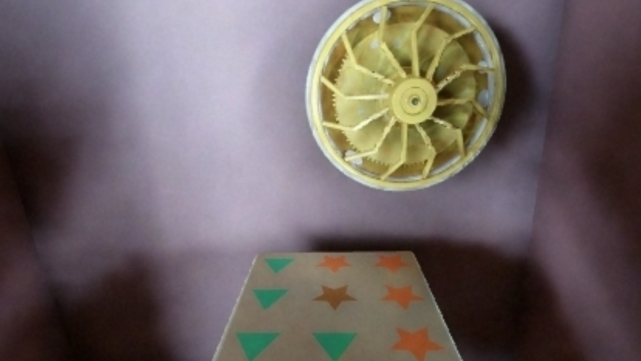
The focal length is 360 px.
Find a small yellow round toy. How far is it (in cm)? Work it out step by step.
Location: (425, 51)
Edges: (332, 162), (479, 14)
Size in the image = sqrt((479 - 332)**2 + (162 - 14)**2) = 209 px
Actual size ~ 4.9 cm
Distance from the camera = focal length * actual size / size in the image = 360 * 4.9 / 209 = 8.4 cm
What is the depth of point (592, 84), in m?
0.095
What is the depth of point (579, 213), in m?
0.102
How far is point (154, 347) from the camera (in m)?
0.153
